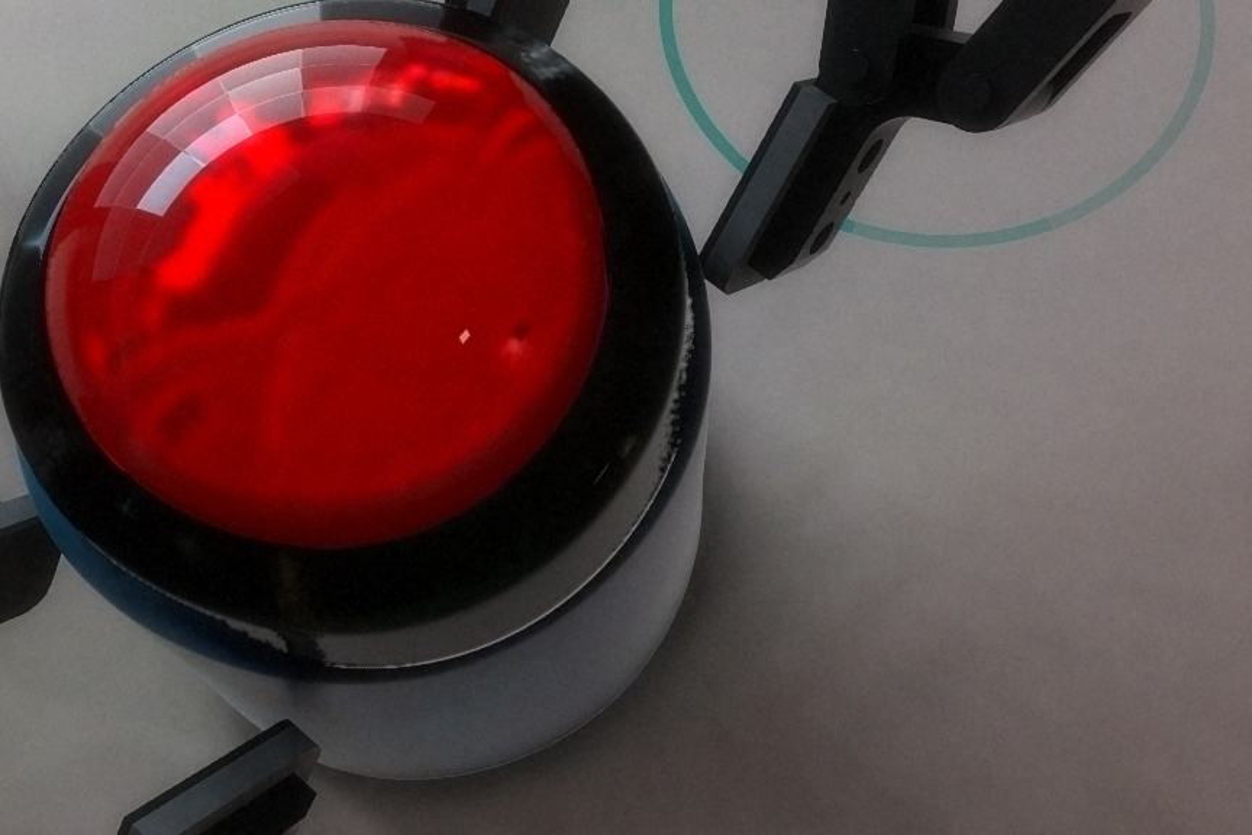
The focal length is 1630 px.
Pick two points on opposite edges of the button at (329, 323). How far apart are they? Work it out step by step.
Actual span: about 12.4 cm
Edges: (88, 120), (675, 614)
Span in pixels = sqrt((675 - 88)^2 + (614 - 120)^2) = 767 px
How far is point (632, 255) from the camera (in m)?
0.225
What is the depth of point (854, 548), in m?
0.313
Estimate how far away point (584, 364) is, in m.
0.224
